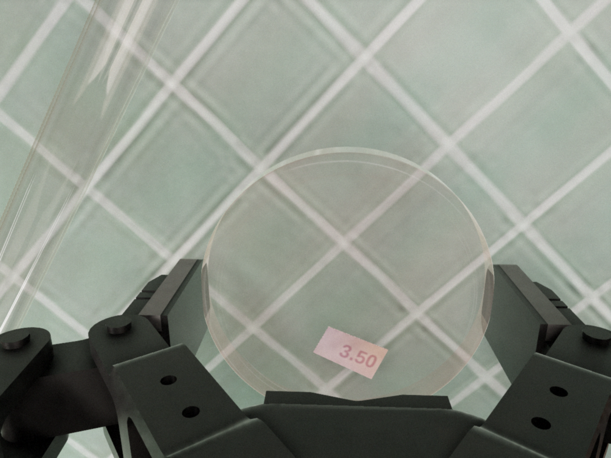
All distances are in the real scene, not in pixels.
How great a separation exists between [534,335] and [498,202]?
6.8 cm

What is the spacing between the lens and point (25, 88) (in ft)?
0.525

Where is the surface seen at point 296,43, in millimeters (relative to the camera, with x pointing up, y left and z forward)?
(57, 3, 152)

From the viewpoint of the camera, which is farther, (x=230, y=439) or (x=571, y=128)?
(x=571, y=128)

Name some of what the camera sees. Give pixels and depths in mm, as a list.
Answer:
- clear rod [72, 115]: 142 mm

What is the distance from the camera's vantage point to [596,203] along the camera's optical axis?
0.165 m

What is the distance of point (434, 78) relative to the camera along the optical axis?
6.06 inches

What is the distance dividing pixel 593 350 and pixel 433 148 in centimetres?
8.5

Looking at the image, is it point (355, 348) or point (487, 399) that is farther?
point (487, 399)

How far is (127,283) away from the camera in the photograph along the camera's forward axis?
0.182 m

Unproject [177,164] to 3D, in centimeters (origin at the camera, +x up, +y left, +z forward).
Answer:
(2.2, 4.3, 16.6)

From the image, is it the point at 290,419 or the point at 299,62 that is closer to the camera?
the point at 290,419

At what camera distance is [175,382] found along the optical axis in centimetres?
7.6

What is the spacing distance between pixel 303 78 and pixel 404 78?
0.032 meters

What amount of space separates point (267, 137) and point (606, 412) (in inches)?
4.70

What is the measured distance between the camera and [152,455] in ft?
0.223

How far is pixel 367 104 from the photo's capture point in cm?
15.7

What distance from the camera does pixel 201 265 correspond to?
0.454 ft
